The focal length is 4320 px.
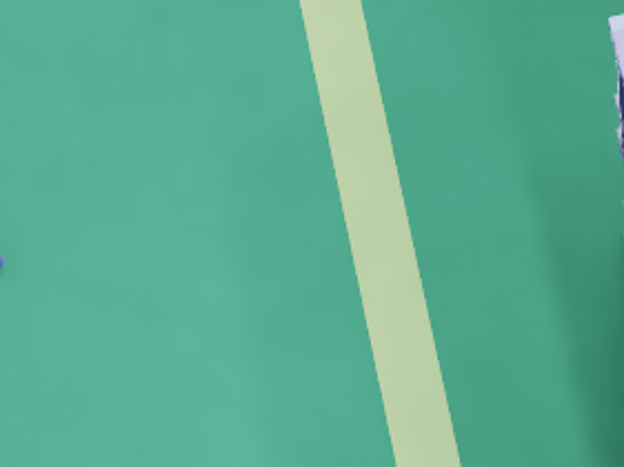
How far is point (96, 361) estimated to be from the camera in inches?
193.38

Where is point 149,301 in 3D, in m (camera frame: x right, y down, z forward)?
(-0.185, 0.077, 4.939)

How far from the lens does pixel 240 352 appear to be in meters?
4.900

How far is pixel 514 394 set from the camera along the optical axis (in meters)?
4.845

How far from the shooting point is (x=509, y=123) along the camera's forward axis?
4.997m

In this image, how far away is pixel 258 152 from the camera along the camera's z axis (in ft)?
16.442

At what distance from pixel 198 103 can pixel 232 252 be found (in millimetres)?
200

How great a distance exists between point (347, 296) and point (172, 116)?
1.040 ft

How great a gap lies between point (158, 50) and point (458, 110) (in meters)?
0.365

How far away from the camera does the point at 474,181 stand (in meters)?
4.968

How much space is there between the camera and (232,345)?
4904 millimetres

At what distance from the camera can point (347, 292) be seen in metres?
4.921

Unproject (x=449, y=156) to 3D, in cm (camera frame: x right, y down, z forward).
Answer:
(15.9, -8.8, 498.6)

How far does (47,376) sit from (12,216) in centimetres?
21.1

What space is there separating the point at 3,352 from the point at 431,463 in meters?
0.513

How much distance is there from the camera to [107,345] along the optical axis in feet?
16.139

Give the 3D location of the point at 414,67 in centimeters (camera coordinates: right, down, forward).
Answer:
(11.9, -19.3, 504.2)
